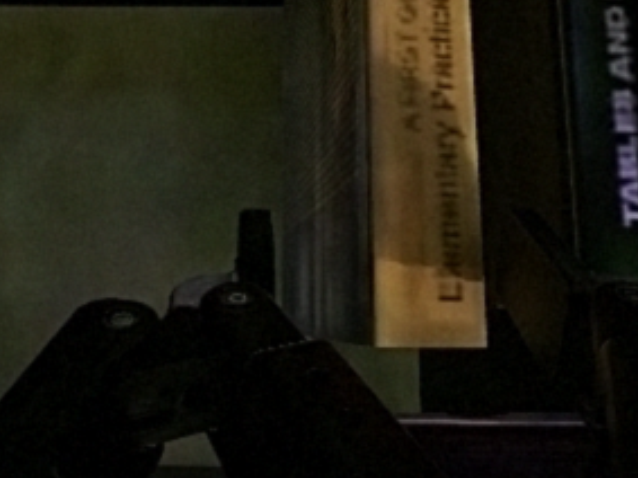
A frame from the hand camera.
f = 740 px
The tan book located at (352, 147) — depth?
It's 7.8 inches away.

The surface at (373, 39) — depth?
It's 7.2 inches away.

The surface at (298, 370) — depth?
It's 3.8 inches away.

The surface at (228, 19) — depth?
It's 22.6 inches away.

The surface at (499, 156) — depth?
It's 9.4 inches away.

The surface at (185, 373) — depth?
It's 4.7 inches away.

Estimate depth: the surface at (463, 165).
The depth is 7.2 inches.

